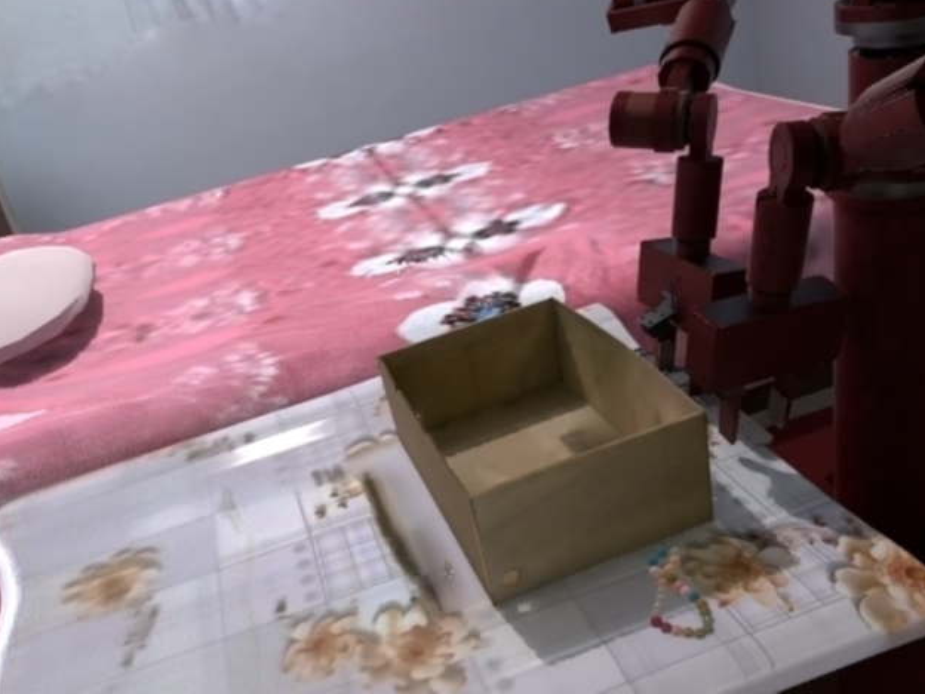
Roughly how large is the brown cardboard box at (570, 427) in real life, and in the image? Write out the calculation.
True size ~ 26.8 cm
Endpoints: (425, 485), (677, 386)
Size in the image = sqrt((677 - 425)**2 + (485 - 386)**2) = 271 px
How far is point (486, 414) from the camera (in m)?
1.061
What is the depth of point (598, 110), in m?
2.214
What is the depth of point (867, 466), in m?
0.975
